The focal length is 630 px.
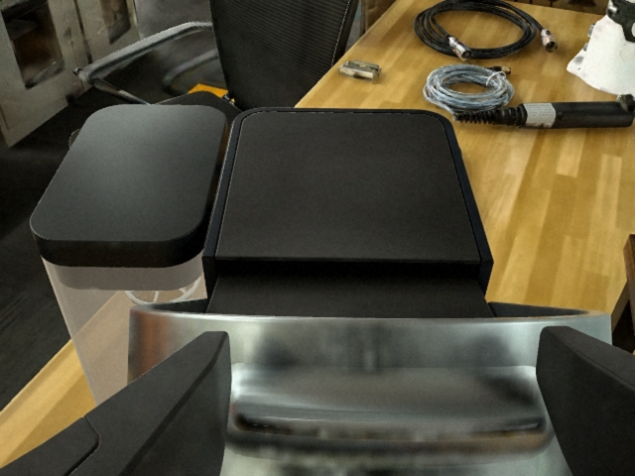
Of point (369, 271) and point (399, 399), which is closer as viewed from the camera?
point (399, 399)

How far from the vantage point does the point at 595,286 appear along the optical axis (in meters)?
0.69

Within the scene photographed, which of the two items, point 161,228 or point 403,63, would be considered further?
point 403,63

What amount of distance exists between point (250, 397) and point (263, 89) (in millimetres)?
1385

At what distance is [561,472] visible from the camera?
11.6cm

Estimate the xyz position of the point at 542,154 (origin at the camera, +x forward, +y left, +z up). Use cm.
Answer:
(88.9, -31.7, 11.8)

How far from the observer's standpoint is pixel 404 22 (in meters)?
1.25

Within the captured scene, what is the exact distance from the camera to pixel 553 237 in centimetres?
75.0

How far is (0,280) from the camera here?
5.701 feet

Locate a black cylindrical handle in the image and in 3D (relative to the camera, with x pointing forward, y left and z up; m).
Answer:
[620,107], at (0.929, -0.447, 0.192)

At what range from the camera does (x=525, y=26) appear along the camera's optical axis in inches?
47.10

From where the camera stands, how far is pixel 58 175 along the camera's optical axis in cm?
30.2

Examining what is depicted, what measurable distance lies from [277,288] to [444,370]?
149mm

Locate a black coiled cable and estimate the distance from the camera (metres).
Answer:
(447, 49), 1.143 metres

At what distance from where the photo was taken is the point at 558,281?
693 millimetres

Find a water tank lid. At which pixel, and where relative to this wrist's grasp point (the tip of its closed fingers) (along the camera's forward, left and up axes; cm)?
[170, 154], offset (20.7, 8.3, 6.3)

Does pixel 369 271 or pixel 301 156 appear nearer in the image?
pixel 369 271

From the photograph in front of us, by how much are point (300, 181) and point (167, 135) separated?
8.2 cm

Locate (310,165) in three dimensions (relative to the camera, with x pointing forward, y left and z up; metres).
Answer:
(0.310, 0.004, 0.036)

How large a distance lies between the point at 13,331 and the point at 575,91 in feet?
4.60

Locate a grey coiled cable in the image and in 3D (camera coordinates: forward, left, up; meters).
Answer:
[442, 94], at (0.967, -0.191, 0.220)
